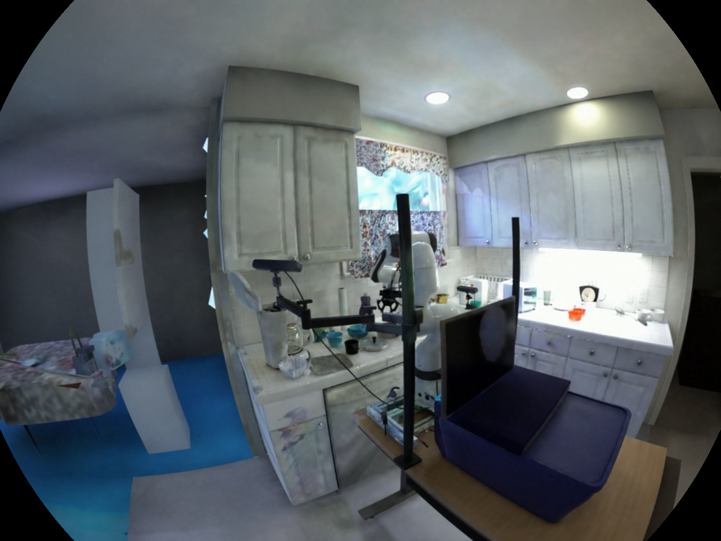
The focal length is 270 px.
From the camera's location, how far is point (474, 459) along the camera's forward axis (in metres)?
0.587

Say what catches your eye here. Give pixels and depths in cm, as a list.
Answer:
- cabinet door [264,162]: 122.3 cm
- floral curtain [381,161]: 189.3 cm
- counter drawer [631,357]: 97.7 cm

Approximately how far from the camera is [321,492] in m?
1.179

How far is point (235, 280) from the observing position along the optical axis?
1068 mm

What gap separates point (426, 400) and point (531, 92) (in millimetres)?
1933

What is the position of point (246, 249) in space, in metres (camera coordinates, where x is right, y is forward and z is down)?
(-0.544, 1.222, -0.099)

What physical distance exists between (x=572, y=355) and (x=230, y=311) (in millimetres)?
2189

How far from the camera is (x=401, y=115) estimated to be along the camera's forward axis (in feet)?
6.115

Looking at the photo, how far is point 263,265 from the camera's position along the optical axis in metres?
0.800

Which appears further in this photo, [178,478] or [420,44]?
[178,478]

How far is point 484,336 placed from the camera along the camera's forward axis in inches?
26.43

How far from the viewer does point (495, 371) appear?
713 millimetres

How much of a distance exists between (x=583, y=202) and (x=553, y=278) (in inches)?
30.47

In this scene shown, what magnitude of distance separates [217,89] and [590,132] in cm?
241.8

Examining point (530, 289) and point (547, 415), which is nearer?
point (547, 415)

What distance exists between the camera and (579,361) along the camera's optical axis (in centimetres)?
130.0

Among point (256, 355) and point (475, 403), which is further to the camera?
point (256, 355)

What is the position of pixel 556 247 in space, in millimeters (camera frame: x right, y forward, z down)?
(1471, 1661, -171)
